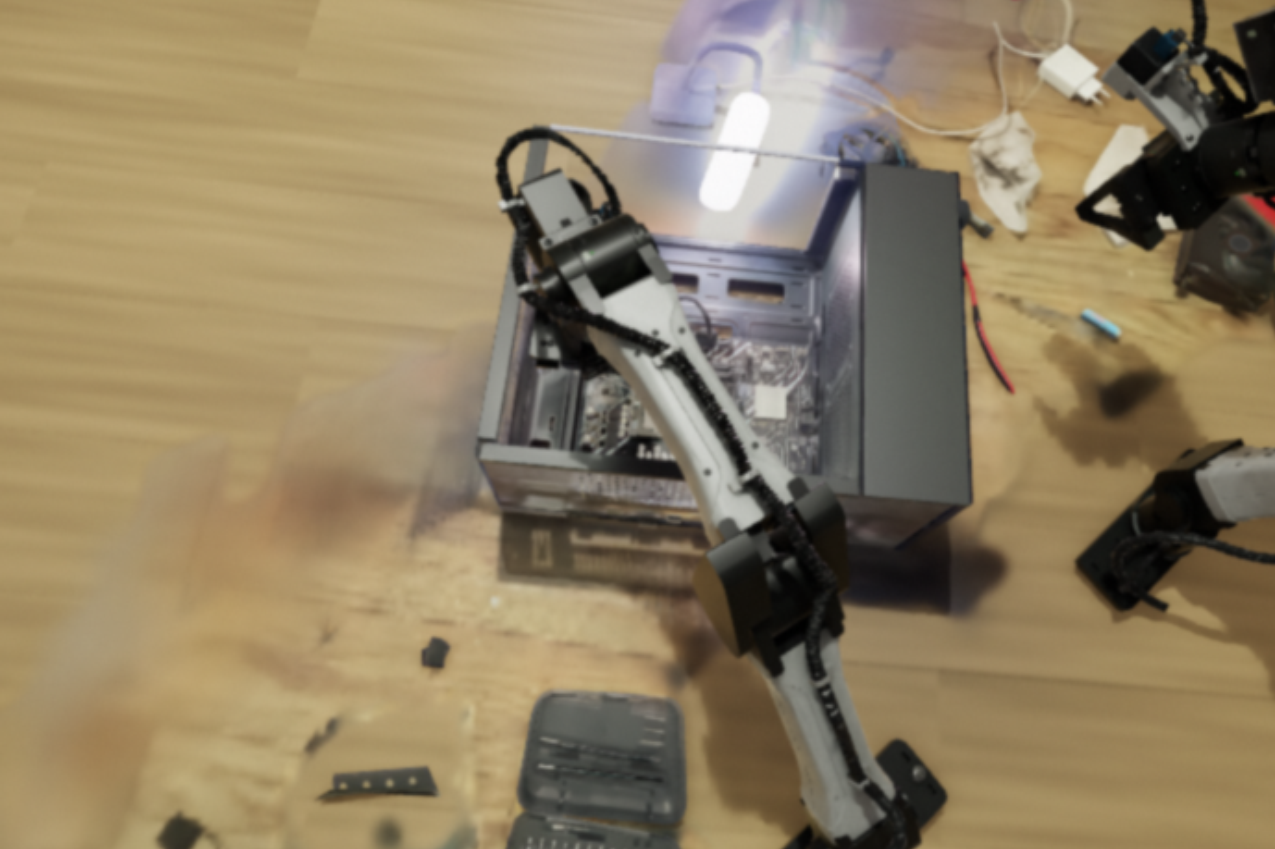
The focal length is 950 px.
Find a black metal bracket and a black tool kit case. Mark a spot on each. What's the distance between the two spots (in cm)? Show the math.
Black metal bracket: at (404, 781), depth ~ 86.0 cm
Black tool kit case: at (543, 824), depth ~ 84.5 cm
Gap in the image plane ~ 13.2 cm
Depth gap = 86.0 - 84.5 = 1.5 cm
Straight-line distance = sqrt(gap in the image plane**2 + depth gap**2) = sqrt(13.2**2 + 1.5**2) = 13.3 cm
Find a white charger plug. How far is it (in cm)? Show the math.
Location: (1072, 78)
Opposite edges: (1047, 57), (1096, 94)
Size in pixels = sqrt((1096 - 1047)**2 + (94 - 57)**2) = 61 px
Real size ~ 7.9 cm
Distance = focal length * real size / size in pixels = 950 * 7.9 / 61 = 123.0 cm
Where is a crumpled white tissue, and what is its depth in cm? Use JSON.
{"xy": [1015, 169], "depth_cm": 118.8}
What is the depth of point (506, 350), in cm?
81.2
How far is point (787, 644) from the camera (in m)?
0.654
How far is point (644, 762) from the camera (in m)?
0.879
